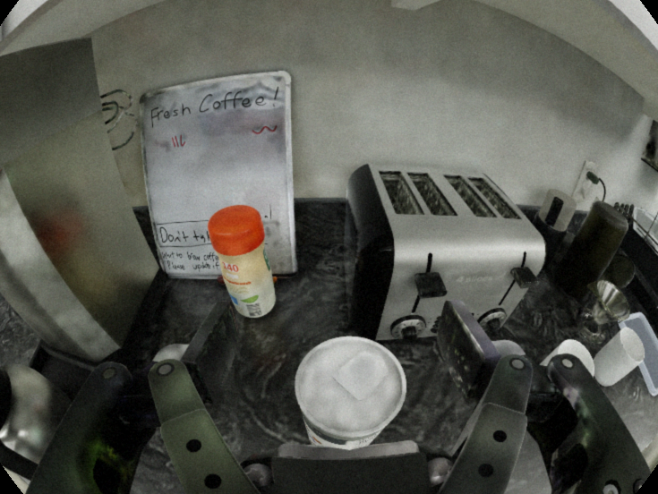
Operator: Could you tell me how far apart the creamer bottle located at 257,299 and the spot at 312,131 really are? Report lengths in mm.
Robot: 291
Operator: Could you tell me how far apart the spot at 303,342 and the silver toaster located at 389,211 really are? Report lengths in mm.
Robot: 227
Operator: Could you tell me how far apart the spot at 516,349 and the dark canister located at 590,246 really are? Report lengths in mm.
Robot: 557
